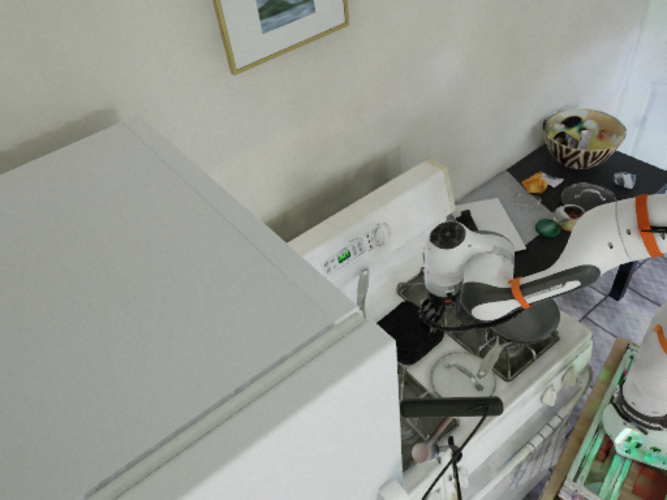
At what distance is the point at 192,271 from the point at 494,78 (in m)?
1.58

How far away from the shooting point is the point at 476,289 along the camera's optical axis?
3.544 ft

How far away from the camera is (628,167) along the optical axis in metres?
2.31

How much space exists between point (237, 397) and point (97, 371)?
0.594ft

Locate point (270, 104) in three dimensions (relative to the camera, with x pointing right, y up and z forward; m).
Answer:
(-0.163, 0.374, 1.459)

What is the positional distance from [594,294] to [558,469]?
1.59 m

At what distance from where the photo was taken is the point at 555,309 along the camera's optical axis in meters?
1.55

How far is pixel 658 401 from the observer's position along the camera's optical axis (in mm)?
1261

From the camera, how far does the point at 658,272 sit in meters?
2.85

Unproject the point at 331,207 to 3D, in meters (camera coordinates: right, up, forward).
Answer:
(-0.006, 0.136, 1.816)

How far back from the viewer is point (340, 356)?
65.6 cm

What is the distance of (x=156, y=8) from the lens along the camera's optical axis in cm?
115.8

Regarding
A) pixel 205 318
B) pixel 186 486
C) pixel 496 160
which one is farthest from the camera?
pixel 496 160

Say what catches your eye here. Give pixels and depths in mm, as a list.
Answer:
- patterned bowl (603, 133): 2342 mm
- grey placemat (507, 188): 2296 mm

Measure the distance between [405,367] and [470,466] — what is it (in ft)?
0.95

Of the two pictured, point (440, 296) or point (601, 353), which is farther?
point (601, 353)

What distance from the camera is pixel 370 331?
677 millimetres

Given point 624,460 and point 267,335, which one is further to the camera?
point 624,460
